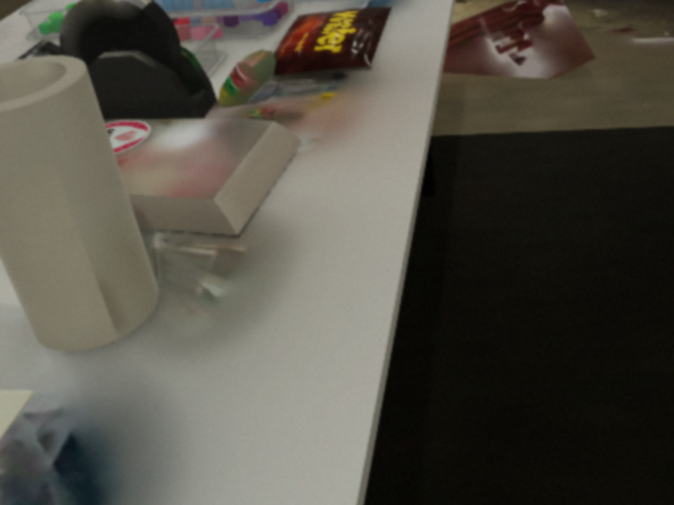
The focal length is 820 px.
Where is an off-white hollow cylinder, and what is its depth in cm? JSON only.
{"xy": [25, 185], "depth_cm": 41.1}
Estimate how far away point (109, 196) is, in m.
0.443
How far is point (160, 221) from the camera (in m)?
0.563
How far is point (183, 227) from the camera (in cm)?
55.8
